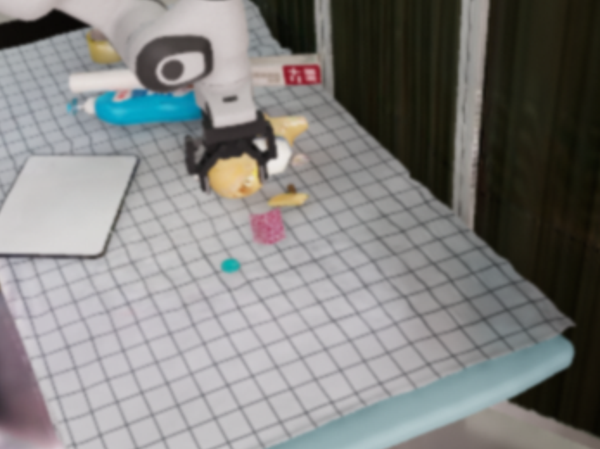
Depth reading at point 599,430 in centimeters? Digits only. -> 196
depth of point 272,57
Answer in centimeters. Digits only. -> 191
Work out how far the blue bottle near 156,111 is from the camera's viewpoint. Answer in centimeters. Digits only. -> 192
Compute the norm of the vector from the whiteboard near 47,218 to the long whitish cylinder near 80,80. Answer in centimeters. Digits only. -> 34
what depth is the whiteboard near 47,218 at
Answer in centimeters. Digits only. -> 172
